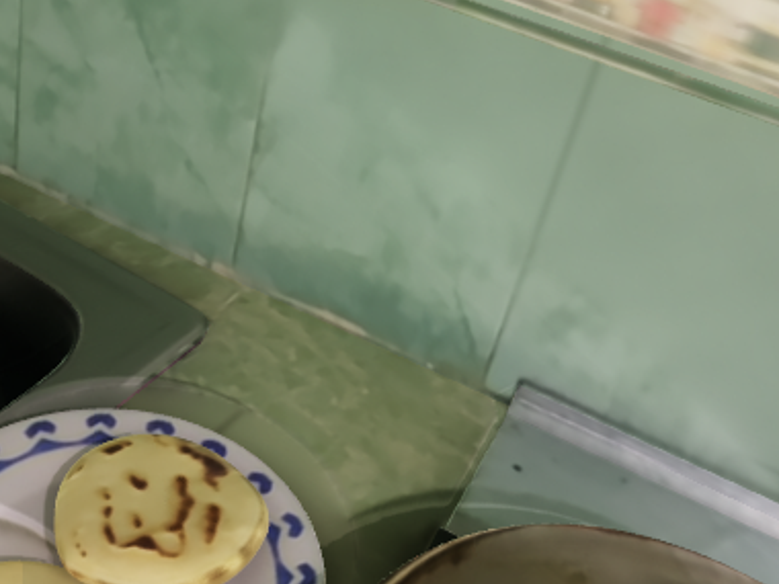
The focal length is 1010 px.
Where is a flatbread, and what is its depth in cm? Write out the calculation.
Position in the image: (136, 484)
Endpoints: (55, 518), (268, 518)
Size in pixels = 268 - 55 = 213 px
Physical size ≈ 10.7 cm
Distance = focal length * physical size / size in pixels = 1010 * 10.7 / 213 = 50.7 cm
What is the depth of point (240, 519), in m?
0.520
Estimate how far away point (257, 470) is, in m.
0.569
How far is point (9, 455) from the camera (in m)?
0.545
